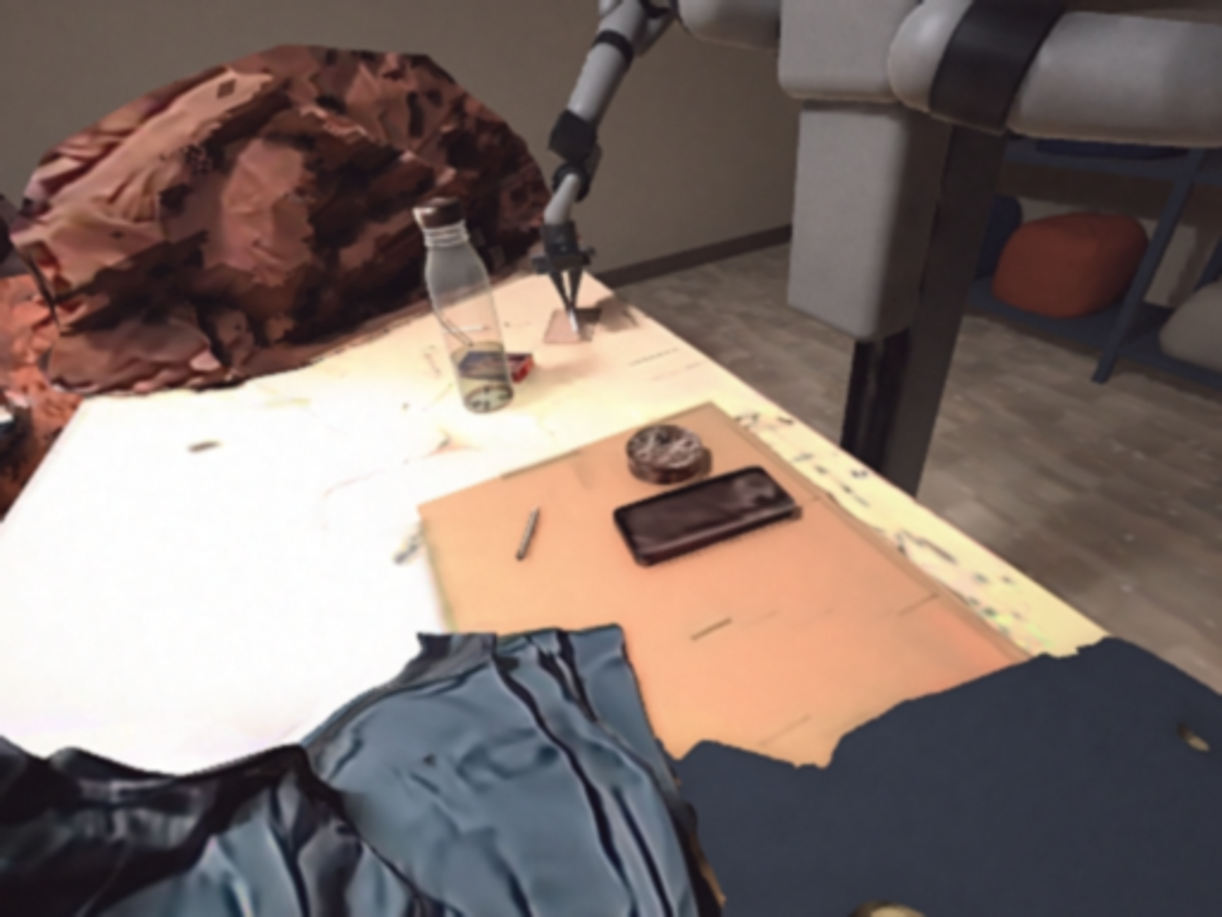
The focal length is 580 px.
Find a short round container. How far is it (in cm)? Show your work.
Position in the image: (664, 450)
Opposite edges: (625, 454), (701, 454)
Apparent span = 701 - 625 = 76 px
Physical span ~ 8.1 cm
Distance from the camera = focal length * physical span / apparent span = 580 * 8.1 / 76 = 61.8 cm
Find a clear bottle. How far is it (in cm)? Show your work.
Position in the image: (473, 371)
Opposite edges: (436, 227), (497, 410)
Apparent span = sqrt((497 - 436)**2 + (410 - 227)**2) = 193 px
Physical span ~ 23.6 cm
Distance from the camera = focal length * physical span / apparent span = 580 * 23.6 / 193 = 70.9 cm
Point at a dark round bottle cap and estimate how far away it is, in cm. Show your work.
Position in the image: (454, 213)
Opposite edges: (415, 219), (462, 207)
Apparent span = sqrt((462 - 415)**2 + (219 - 207)**2) = 49 px
Physical span ~ 5.5 cm
Distance from the camera = focal length * physical span / apparent span = 580 * 5.5 / 49 = 65.1 cm
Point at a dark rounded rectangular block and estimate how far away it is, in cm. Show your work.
Position in the image: (681, 533)
Opposite edges: (623, 540), (782, 487)
Apparent span = sqrt((782 - 623)**2 + (540 - 487)**2) = 168 px
Physical span ~ 16.9 cm
Distance from the camera = focal length * physical span / apparent span = 580 * 16.9 / 168 = 58.3 cm
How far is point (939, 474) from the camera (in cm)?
195.3
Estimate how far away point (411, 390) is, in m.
0.873
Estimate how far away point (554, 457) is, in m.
0.689
